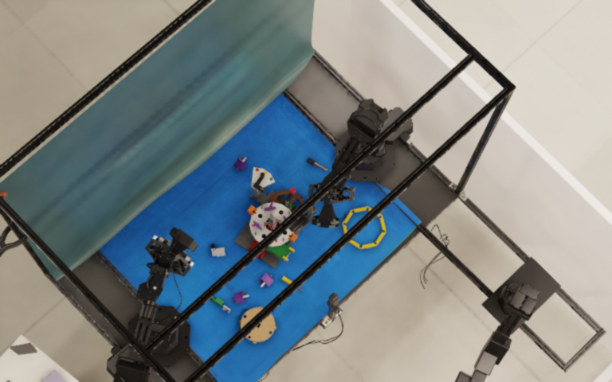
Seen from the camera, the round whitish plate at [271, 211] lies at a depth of 4.36 metres.
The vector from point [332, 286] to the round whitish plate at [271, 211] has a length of 0.33 metres.
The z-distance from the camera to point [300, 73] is 4.59 metres.
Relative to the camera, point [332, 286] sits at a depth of 4.37 metres.
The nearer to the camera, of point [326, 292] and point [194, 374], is point [194, 374].
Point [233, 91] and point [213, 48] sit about 0.47 metres from each other.
